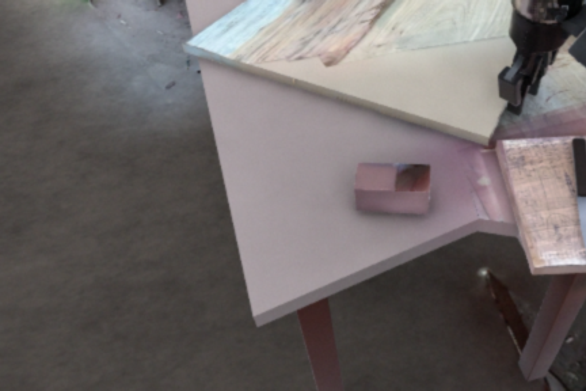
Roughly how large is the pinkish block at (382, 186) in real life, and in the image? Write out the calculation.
Real size ≈ 9.5 cm
Edges: (354, 185), (429, 189)
Apparent size = sqrt((429 - 354)^2 + (189 - 185)^2) = 75 px
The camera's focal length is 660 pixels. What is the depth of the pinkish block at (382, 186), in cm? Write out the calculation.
Depth = focal length * real size / apparent size = 660 * 9.5 / 75 = 83.6 cm
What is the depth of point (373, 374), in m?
1.59
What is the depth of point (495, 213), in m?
0.85
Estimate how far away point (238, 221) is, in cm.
87.0
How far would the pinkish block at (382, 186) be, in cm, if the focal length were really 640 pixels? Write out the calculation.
Depth = focal length * real size / apparent size = 640 * 9.5 / 75 = 81.1 cm
